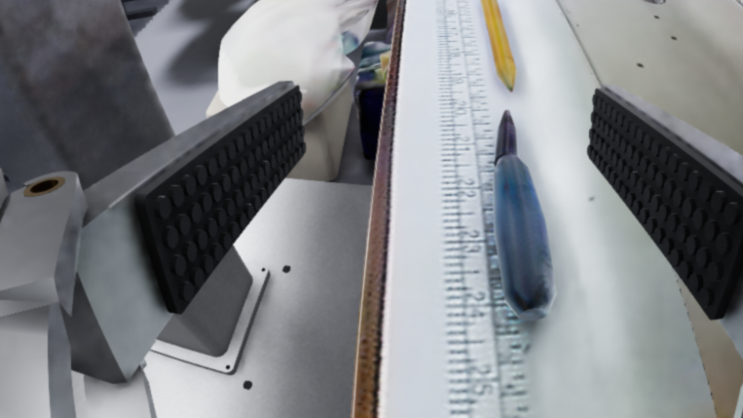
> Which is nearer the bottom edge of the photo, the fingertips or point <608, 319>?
point <608, 319>
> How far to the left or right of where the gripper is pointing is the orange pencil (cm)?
2.9 to the right
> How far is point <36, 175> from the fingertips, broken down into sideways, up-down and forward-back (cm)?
35.2 to the left, 8.4 down and 13.3 forward
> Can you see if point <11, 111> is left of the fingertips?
yes
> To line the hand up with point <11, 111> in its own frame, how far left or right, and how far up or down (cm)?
32.4 to the left and 1.9 down
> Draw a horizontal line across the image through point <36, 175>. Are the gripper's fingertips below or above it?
above
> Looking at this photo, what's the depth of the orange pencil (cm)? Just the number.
27.6
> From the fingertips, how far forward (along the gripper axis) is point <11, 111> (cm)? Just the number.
10.1
